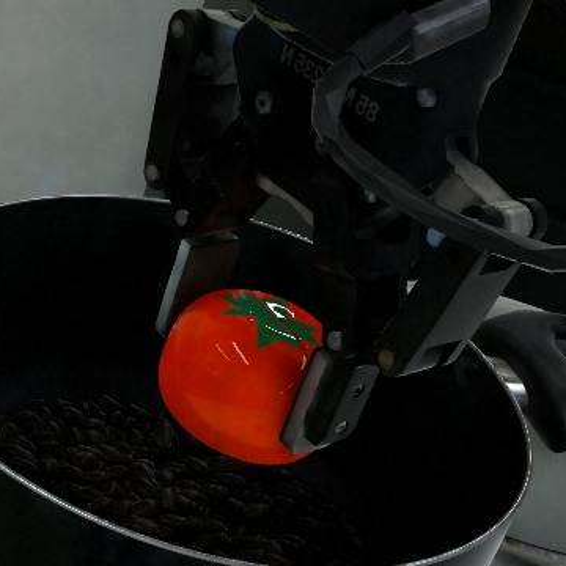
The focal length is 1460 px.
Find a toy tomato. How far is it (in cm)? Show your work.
Position in the image: (211, 393)
Endpoints: (230, 455), (247, 289)
Size in the image = sqrt((247 - 230)^2 + (455 - 289)^2) = 167 px
Physical size: about 5.5 cm
Distance from the camera = focal length * physical size / size in the image = 1460 * 5.5 / 167 = 48.1 cm
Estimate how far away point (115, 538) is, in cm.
44.4
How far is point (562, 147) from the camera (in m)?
0.92
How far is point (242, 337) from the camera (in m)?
0.45
